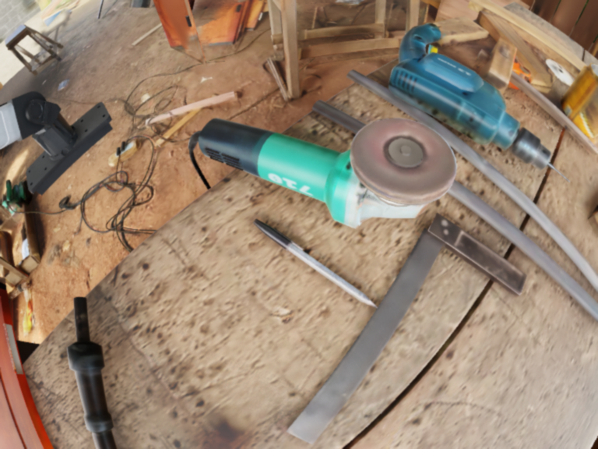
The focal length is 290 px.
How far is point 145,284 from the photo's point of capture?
0.980 feet

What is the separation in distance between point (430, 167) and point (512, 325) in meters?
0.215

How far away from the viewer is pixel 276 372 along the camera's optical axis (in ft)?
0.843

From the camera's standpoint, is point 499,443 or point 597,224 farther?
point 597,224

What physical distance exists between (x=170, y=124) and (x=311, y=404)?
161.2cm

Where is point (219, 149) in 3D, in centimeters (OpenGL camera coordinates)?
(-9.0, 8.5, -31.7)

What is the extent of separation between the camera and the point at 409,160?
21.0 cm

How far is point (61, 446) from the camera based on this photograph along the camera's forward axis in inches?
8.25

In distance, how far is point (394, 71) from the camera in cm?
35.1

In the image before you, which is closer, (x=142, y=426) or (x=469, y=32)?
(x=142, y=426)

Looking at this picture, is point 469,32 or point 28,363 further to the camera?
point 469,32

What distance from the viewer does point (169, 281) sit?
0.300m

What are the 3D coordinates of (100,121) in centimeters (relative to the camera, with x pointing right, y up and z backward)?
(-33.3, 17.2, -39.4)

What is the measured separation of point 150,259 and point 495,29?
81.8 centimetres

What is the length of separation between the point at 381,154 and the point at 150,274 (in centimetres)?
27.3

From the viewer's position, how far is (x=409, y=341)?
262 millimetres

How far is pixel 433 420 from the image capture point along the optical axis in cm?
22.4
